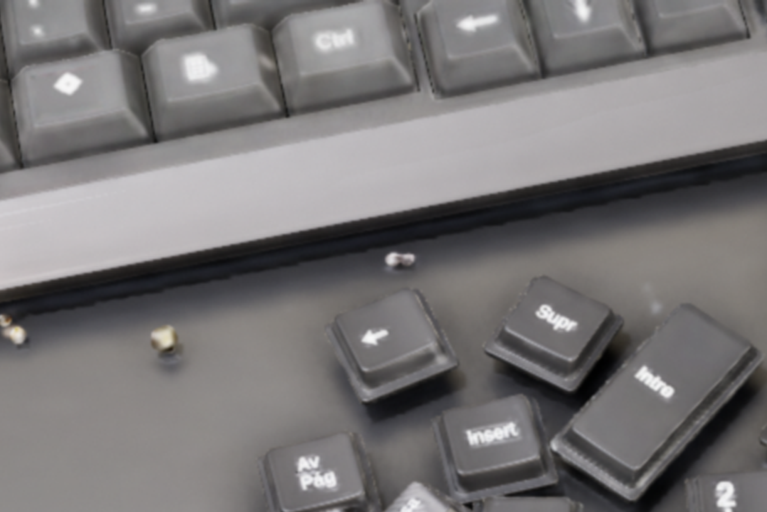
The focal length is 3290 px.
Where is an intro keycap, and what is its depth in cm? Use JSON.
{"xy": [648, 423], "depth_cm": 54.1}
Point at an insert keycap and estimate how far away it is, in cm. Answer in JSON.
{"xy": [510, 428], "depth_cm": 54.2}
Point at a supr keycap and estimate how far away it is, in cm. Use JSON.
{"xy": [565, 342], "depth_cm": 55.1}
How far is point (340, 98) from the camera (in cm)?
57.3
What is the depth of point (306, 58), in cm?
57.2
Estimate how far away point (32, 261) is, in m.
0.565
